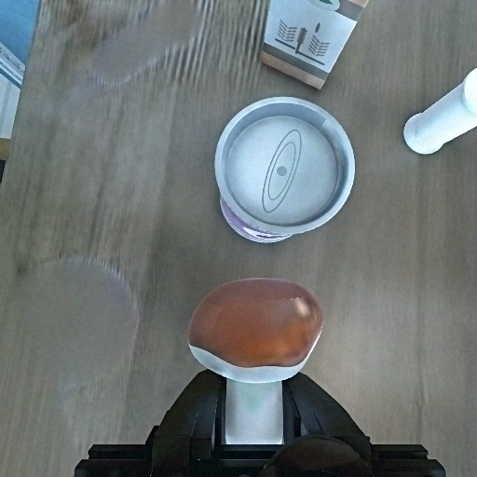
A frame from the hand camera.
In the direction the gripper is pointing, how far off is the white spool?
~0.9 inches
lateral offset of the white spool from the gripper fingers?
Right: 4.6 inches
